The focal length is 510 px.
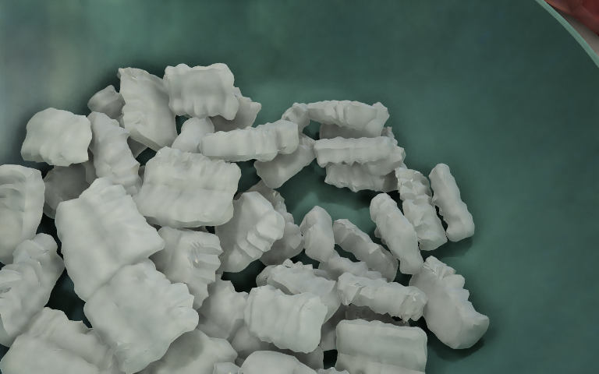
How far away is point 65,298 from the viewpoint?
0.148 meters

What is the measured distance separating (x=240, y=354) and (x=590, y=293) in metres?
0.088

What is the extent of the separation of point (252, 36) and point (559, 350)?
5.38 inches

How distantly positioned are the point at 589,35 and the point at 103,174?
214mm

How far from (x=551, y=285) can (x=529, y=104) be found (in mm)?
52

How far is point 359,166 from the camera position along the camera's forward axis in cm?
16.9

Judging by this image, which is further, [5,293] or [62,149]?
[62,149]

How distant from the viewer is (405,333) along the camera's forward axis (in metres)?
0.131

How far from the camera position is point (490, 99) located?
0.158m

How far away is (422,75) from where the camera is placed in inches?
6.84

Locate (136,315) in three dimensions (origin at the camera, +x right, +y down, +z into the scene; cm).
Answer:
(-4.1, 3.2, 12.7)

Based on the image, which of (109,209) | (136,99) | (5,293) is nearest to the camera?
(5,293)

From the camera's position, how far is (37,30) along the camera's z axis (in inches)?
5.76

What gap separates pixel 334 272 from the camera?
15.5 cm

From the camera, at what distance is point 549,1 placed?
23.5 cm

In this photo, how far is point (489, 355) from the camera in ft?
0.440

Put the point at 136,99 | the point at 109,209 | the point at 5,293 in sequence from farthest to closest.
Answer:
the point at 136,99, the point at 109,209, the point at 5,293

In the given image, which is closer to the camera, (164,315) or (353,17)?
(164,315)

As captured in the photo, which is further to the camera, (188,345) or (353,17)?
(353,17)

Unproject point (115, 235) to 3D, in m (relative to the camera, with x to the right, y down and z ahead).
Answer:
(-0.048, 0.013, 0.132)

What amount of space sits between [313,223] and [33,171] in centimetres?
8.0

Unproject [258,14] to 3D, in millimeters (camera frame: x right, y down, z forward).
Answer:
(-14, -61, 178)
